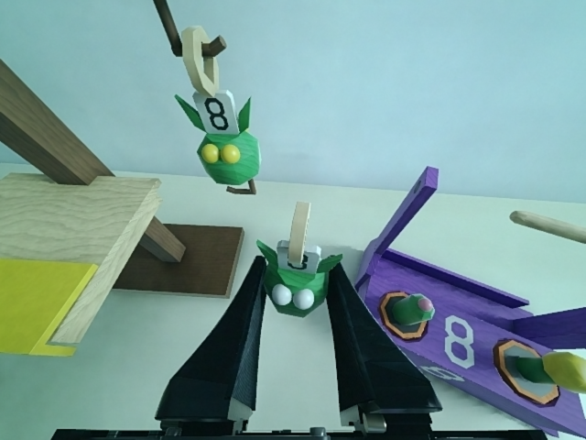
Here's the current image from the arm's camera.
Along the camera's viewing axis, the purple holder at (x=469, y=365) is 0.17 meters out.
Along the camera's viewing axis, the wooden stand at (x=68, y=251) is 0.12 meters out.
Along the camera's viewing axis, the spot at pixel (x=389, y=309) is 0.19 meters out.
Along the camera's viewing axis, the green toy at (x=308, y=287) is 0.10 meters out.
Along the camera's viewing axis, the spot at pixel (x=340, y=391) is 0.09 meters out.
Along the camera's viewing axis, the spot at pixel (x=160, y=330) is 0.23 meters out.
